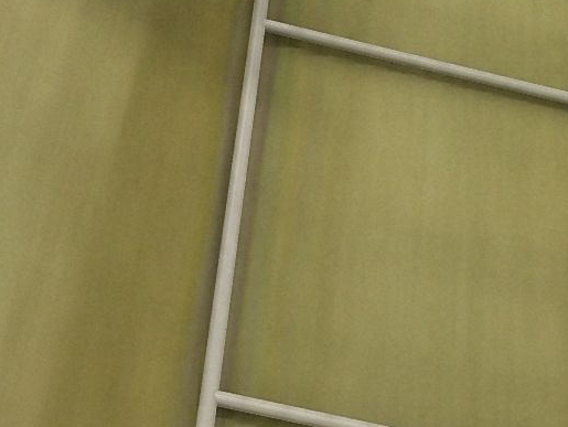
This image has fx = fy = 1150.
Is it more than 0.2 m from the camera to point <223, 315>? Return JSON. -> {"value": true}
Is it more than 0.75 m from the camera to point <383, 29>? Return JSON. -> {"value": false}
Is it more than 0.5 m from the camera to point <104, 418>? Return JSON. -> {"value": false}
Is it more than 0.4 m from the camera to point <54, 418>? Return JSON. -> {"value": false}
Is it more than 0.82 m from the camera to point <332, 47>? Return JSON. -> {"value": false}
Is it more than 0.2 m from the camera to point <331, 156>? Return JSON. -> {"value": true}
